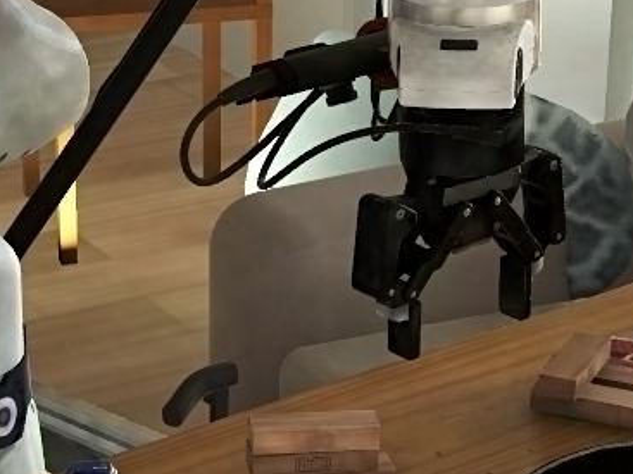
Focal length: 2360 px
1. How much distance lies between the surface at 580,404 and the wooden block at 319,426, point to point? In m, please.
0.20
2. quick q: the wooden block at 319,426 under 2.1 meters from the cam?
Yes.
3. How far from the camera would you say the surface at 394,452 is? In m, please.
1.45
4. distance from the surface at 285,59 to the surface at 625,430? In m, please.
0.33
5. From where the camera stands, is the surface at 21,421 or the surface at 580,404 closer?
surface at 580,404
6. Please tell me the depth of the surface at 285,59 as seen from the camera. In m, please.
1.37
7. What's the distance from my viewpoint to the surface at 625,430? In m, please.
1.48
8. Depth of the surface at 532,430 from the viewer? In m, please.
1.48
